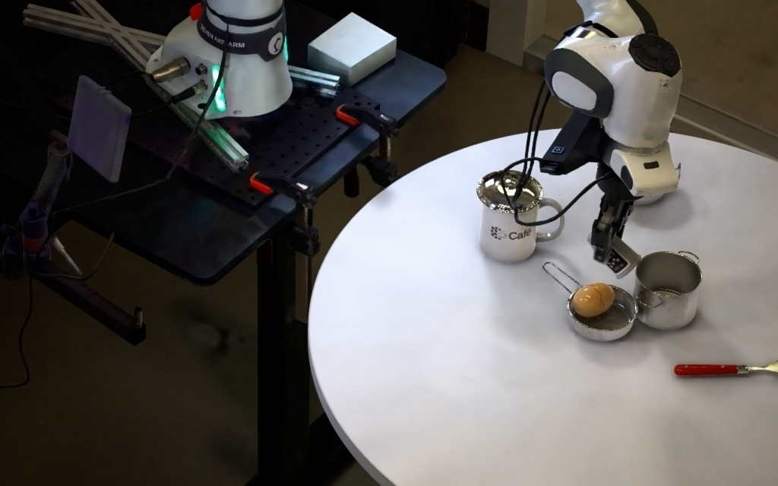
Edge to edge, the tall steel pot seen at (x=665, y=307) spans 0.3 feet.
